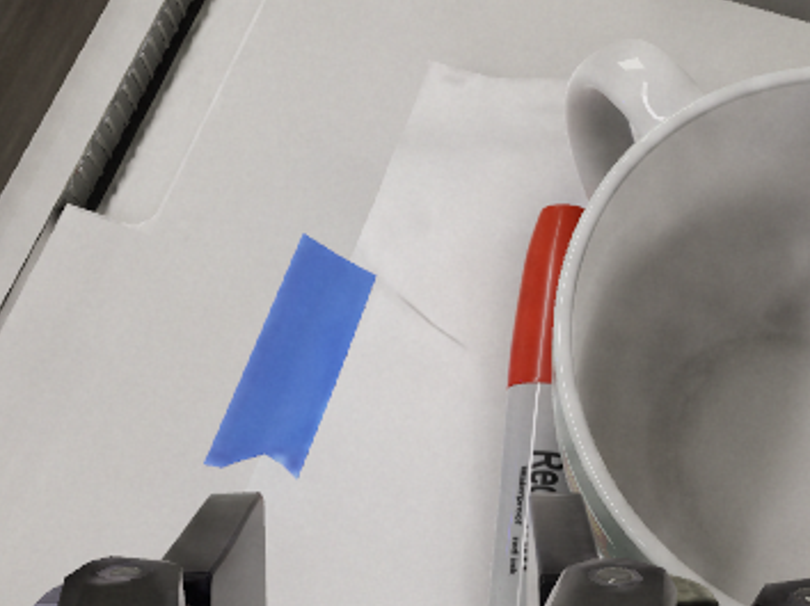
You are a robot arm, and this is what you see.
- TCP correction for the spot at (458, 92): Right by 6 mm; up by 67 mm.
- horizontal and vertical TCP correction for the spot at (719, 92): Right by 60 mm; up by 65 mm.
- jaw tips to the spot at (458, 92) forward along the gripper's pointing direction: 209 mm.
